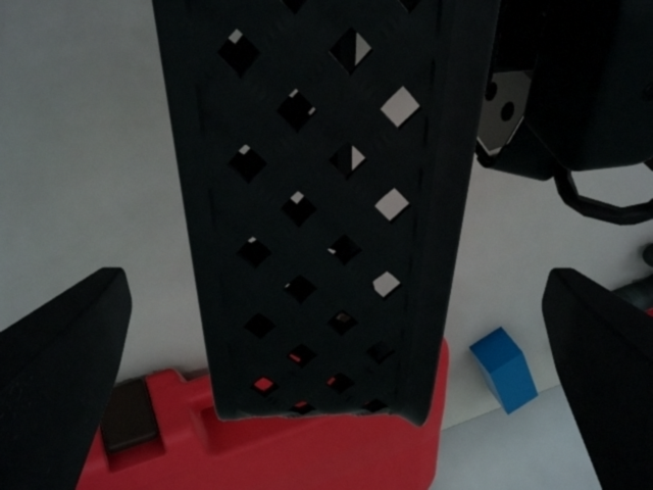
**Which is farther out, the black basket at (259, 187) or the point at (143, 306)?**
The point at (143, 306) is deeper.

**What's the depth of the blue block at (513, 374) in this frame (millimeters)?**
Somewhere near 629 millimeters.

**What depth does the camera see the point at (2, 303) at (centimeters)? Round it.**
The point at (2, 303) sits about 42 centimeters away.

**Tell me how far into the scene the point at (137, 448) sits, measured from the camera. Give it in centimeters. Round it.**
The camera is 46 centimeters from the point at (137, 448).

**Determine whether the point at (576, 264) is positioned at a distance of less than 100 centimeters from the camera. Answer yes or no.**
yes

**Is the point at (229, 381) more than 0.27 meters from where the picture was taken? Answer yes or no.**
no

